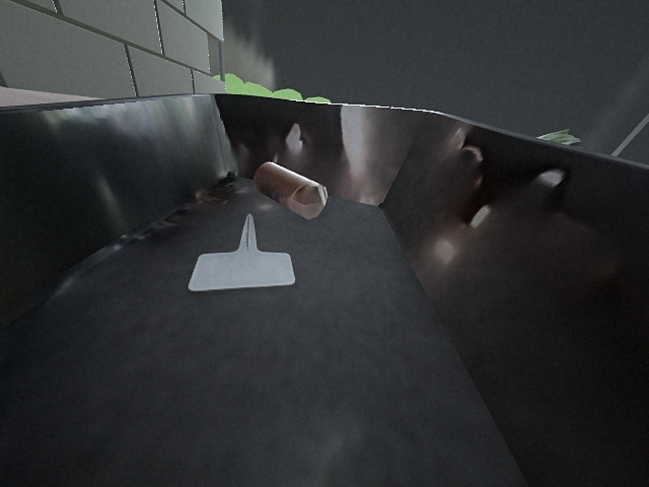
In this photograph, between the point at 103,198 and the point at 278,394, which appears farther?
the point at 103,198

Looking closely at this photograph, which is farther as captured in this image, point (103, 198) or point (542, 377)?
point (103, 198)

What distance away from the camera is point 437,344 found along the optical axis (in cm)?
11.8

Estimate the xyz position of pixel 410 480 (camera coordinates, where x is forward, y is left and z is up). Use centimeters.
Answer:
(7.0, -3.1, -8.5)

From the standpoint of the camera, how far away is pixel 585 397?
0.234ft

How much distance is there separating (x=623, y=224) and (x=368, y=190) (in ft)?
0.745

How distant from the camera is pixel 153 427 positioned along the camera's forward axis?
2.68 inches

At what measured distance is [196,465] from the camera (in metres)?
0.063

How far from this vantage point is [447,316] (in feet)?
0.436

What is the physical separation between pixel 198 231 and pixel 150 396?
11.5 cm

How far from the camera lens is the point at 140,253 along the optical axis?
12.9cm

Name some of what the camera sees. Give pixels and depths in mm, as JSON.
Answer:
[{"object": "tag", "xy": [206, 270], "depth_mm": 126}, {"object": "cylinder", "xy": [291, 184], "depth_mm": 203}]

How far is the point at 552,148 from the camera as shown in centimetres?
10.5

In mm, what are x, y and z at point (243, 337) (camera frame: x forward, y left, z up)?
(99, 41, -47)

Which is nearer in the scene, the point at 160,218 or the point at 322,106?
the point at 160,218

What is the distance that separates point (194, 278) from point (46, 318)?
0.057 m

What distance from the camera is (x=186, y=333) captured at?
3.74 inches

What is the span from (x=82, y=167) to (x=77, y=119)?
28mm
